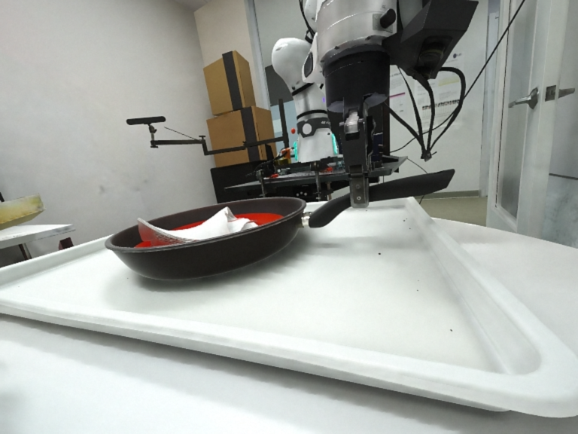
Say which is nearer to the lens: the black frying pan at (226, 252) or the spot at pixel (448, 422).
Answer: The spot at pixel (448, 422).
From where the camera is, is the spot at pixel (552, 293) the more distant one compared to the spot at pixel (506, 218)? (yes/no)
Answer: No.
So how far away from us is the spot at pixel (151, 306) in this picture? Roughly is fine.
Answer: 24 centimeters.
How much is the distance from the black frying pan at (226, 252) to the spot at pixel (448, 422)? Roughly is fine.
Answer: 22 centimeters.
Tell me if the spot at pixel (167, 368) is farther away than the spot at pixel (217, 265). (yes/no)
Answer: No.
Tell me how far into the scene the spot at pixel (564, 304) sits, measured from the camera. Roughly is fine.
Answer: 16 centimeters.
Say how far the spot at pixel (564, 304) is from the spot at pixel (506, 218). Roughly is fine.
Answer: 172 centimeters.
